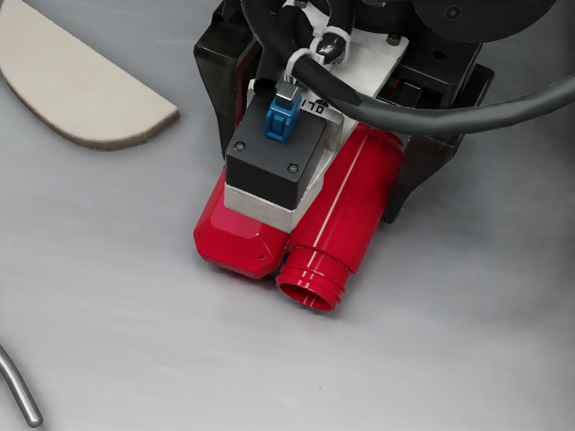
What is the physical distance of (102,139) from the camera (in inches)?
30.69

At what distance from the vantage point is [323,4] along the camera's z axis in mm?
673

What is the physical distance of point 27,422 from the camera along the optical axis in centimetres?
72.9

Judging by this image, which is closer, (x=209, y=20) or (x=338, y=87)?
(x=338, y=87)

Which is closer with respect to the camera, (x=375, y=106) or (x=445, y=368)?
(x=375, y=106)

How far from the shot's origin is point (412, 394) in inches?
29.29

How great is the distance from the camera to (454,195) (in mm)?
778

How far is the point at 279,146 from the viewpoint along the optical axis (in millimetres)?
620

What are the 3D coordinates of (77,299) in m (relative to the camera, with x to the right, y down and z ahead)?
(-0.094, 0.038, 0.764)

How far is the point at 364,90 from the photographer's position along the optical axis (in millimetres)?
657

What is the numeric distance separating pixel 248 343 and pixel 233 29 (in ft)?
0.464

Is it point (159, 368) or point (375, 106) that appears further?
point (159, 368)

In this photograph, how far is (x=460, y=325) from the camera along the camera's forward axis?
29.72 inches

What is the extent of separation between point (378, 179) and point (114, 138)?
128 millimetres

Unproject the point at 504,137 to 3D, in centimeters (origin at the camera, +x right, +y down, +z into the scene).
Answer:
(10.0, -3.6, 78.8)

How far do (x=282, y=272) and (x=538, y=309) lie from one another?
11.8 cm

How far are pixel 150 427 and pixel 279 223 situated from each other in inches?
5.56
